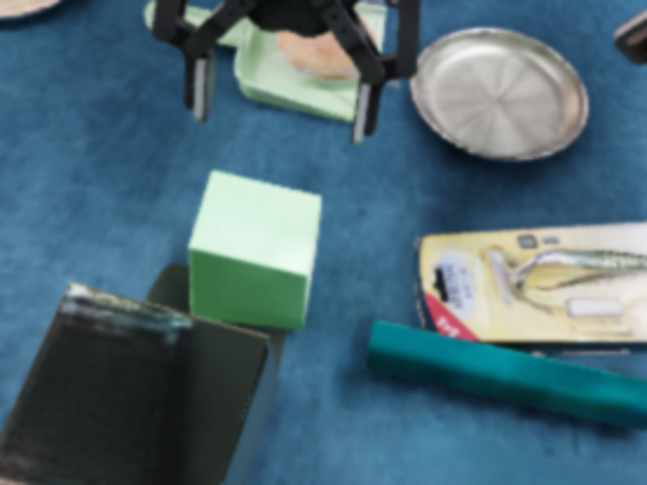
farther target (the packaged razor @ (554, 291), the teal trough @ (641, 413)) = The packaged razor.
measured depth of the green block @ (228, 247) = 450 millimeters.
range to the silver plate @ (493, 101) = 616 millimeters.
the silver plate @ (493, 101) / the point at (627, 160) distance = 112 millimeters.
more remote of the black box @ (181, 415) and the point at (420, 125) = The point at (420, 125).
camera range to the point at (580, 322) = 504 millimeters.
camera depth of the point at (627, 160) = 593 millimeters.
